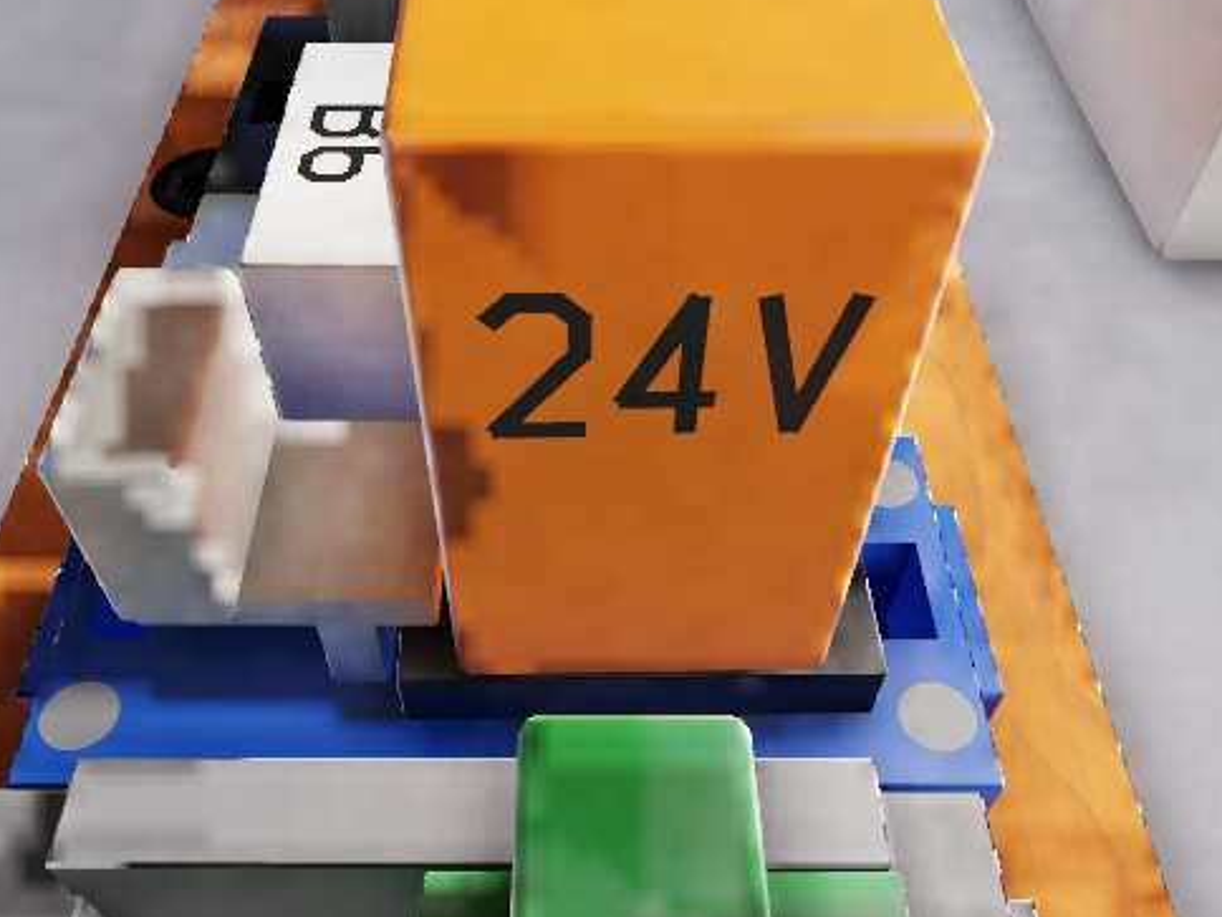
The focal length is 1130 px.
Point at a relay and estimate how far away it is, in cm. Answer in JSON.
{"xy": [576, 87], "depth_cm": 5.0}
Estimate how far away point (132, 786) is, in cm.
7.8
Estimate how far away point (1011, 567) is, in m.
0.128
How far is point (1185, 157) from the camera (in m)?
0.167
